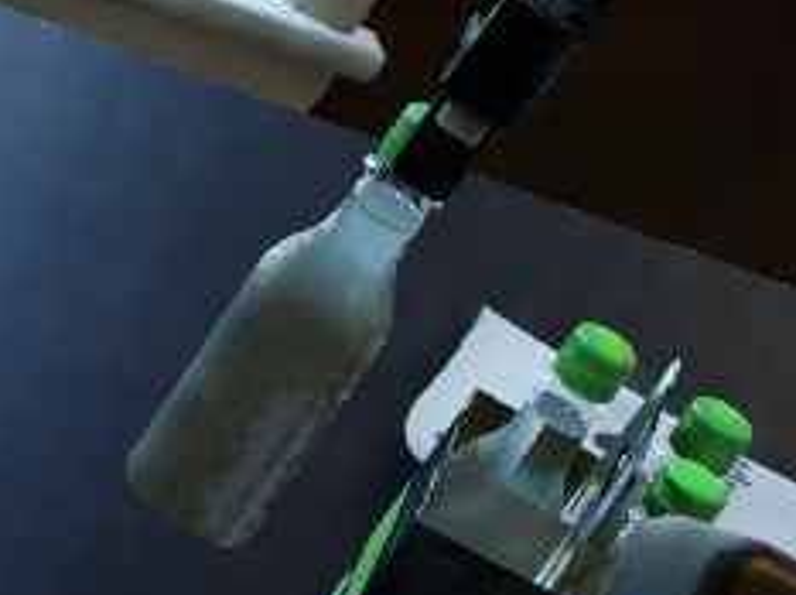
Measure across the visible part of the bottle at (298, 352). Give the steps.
Real size ≈ 4.9 cm
Edges: (229, 305), (351, 388)
Size in pixels = sqrt((351 - 229)^2 + (388 - 305)^2) = 148 px
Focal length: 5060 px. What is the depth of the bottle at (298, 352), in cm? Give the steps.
Distance from the camera = focal length * real size / size in pixels = 5060 * 4.9 / 148 = 167.5 cm
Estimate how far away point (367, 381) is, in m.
2.064
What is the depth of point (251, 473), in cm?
167.3
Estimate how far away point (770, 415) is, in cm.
224.8
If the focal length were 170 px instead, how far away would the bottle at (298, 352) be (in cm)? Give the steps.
Distance from the camera = focal length * real size / size in pixels = 170 * 4.9 / 148 = 5.6 cm
